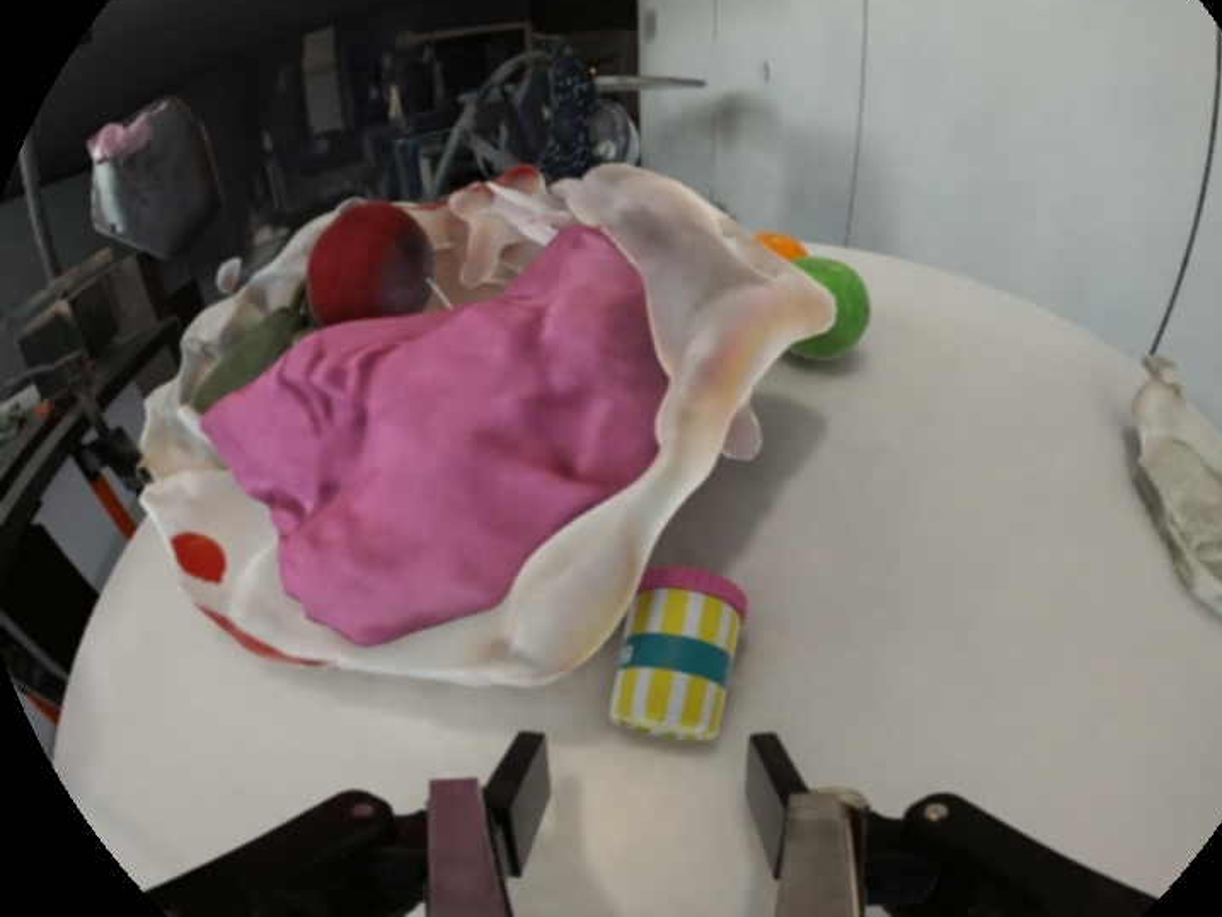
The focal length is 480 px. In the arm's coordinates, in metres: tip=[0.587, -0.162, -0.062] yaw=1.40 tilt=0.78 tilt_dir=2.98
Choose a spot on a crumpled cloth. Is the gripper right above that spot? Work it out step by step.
Crumpled cloth: at (1170, 433)
Where the gripper would land: (651, 778)
Error right in the picture: about 0.364 m
Error up in the picture: about 0.120 m
Picture right, in the arm's axes = (cos(yaw), sin(yaw)) = (cos(1.40), sin(1.40)) = (0.170, 0.985)
Picture up, in the arm's axes = (-sin(yaw), cos(yaw)) = (-0.985, 0.170)
Move = error right * picture right + error up * picture up = 0.364 * (0.170, 0.985) + 0.120 * (-0.985, 0.170) = (-0.056, 0.379) m
Goal = tip + move = (0.587, -0.162) + (-0.056, 0.379) = (0.531, 0.217) m
Length of the move = sqrt((-0.056)^2 + 0.379^2) = 0.383 m
Lined up (within 0.02 m)? 0.383 >= 0.02, so no
